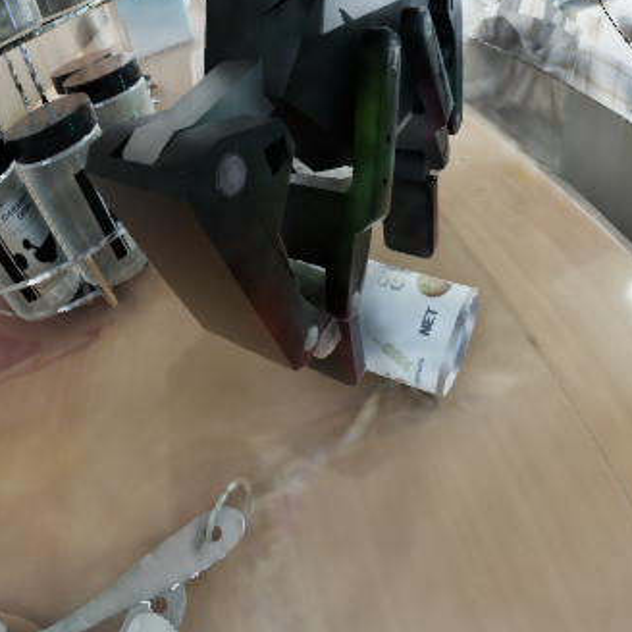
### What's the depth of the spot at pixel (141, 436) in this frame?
17.6 cm

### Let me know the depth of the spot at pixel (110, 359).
20.4 cm

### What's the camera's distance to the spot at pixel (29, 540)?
14.4 cm

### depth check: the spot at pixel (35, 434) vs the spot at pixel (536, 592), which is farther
the spot at pixel (35, 434)

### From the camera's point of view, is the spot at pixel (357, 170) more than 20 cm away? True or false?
false

